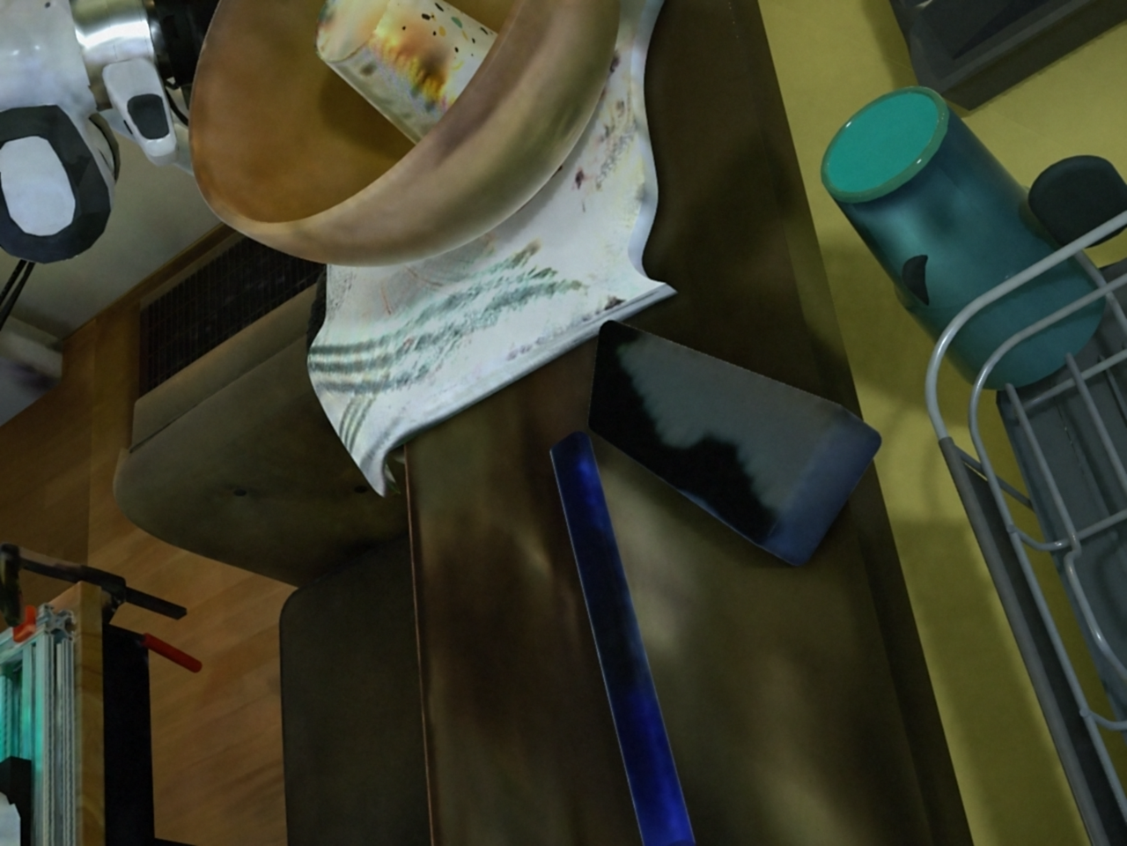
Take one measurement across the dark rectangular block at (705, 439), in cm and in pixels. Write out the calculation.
Physical span ≈ 6.2 cm
Edge pixels: (675, 488), (750, 371)
Span in pixels = sqrt((750 - 675)^2 + (488 - 371)^2) = 139 px
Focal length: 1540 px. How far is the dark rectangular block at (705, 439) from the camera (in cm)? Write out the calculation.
Depth = focal length * physical span / span in pixels = 1540 * 6.2 / 139 = 68.7 cm
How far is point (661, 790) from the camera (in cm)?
61.5
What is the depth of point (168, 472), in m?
1.68
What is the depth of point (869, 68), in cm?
96.9
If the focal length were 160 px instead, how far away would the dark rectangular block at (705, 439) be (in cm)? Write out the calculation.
Depth = focal length * physical span / span in pixels = 160 * 6.2 / 139 = 7.1 cm
